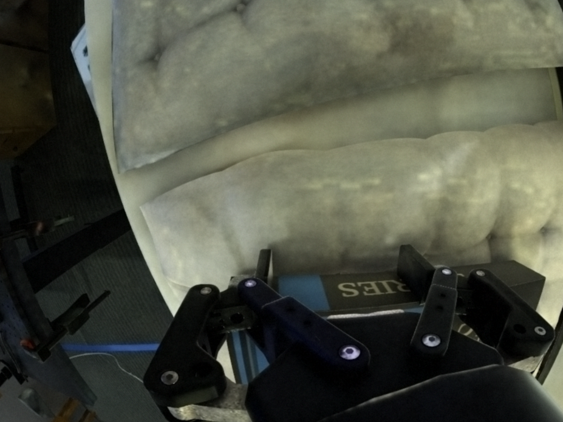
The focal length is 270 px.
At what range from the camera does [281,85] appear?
5.92 inches

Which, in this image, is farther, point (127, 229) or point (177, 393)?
point (127, 229)

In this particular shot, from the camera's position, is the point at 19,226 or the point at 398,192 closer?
the point at 398,192

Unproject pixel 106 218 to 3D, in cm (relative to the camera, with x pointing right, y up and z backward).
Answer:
(-52.4, -2.3, -68.1)

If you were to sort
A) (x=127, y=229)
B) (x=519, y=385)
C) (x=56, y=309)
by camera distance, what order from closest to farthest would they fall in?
(x=519, y=385) → (x=127, y=229) → (x=56, y=309)

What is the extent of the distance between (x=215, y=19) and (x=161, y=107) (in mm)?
64

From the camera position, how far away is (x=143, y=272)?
110.1 cm

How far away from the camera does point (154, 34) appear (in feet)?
0.439

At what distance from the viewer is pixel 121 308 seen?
117.8 centimetres

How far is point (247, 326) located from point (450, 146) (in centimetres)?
15.9

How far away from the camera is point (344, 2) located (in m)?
0.119

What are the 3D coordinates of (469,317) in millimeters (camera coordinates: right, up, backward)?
(93, -54, -102)

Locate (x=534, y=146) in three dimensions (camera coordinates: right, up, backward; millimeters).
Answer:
(189, 48, -131)

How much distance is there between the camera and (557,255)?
147 millimetres

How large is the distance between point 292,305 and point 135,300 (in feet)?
4.452

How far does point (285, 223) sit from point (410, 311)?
0.086 meters

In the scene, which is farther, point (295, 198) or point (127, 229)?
point (127, 229)

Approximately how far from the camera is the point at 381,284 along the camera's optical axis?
0.146 m

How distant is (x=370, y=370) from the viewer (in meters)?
0.065

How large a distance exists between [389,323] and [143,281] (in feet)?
4.190

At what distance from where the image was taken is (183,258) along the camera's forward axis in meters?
0.170

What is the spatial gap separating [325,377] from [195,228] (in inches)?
4.88

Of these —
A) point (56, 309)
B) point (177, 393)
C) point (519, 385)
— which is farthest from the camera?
point (56, 309)
